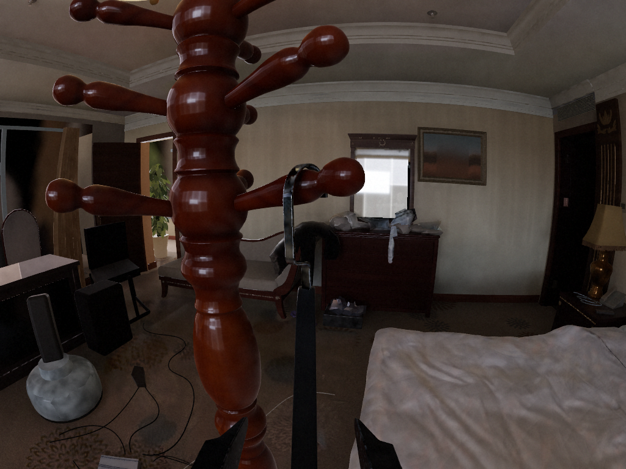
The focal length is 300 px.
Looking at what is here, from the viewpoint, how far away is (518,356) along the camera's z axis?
109.0 cm

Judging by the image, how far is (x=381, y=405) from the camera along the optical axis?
2.974 feet

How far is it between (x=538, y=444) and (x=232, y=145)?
113.6 centimetres

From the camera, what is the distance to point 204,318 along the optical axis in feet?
0.877

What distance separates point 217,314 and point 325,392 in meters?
1.798

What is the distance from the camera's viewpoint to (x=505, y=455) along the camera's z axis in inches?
22.55

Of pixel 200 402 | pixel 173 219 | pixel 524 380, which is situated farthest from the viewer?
pixel 200 402

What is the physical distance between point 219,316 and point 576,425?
4.028ft

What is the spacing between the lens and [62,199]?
0.549 ft

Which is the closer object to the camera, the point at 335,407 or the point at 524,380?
the point at 524,380

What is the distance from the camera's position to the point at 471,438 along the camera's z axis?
68.2 centimetres

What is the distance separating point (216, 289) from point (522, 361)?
4.721 ft

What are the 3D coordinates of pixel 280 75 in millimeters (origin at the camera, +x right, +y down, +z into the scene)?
(-22, -109, 182)

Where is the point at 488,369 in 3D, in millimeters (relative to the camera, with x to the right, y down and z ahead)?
(776, 595, 1051)

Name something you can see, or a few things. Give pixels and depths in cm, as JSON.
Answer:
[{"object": "reddish-brown wooden clothes stand", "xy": [217, 264], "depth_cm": 25.1}, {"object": "black clothes hanger", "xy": [305, 407], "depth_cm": 14.7}]

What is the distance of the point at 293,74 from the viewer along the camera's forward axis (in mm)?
181

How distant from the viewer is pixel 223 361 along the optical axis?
265 mm

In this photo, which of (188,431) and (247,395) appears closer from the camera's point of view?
(247,395)
